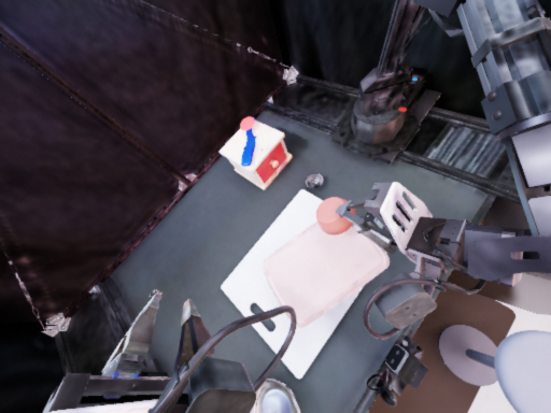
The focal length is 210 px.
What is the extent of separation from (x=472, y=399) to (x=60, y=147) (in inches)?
64.43

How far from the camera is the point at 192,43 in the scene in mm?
549

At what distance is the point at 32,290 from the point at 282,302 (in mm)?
702

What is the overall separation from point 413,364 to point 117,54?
85.0 centimetres

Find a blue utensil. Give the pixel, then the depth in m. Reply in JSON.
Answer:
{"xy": [248, 161], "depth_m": 0.560}

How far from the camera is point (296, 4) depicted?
0.612 metres

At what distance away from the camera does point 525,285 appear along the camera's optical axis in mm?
685

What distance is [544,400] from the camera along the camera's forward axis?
1.658 ft

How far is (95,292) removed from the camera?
0.652 meters

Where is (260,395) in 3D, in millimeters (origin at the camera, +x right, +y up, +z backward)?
(-30, -395, -430)

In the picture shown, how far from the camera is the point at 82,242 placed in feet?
1.949

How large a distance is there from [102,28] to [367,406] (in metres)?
0.903

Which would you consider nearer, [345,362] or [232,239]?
[345,362]

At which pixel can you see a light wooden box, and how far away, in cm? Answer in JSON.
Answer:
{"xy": [263, 170], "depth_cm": 60.9}

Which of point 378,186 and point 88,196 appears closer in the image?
point 378,186

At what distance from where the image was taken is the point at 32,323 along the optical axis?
0.592 meters

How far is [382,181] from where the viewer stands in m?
0.555

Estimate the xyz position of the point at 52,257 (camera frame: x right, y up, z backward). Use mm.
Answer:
(-605, -138, -558)

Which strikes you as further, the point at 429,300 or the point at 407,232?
the point at 407,232
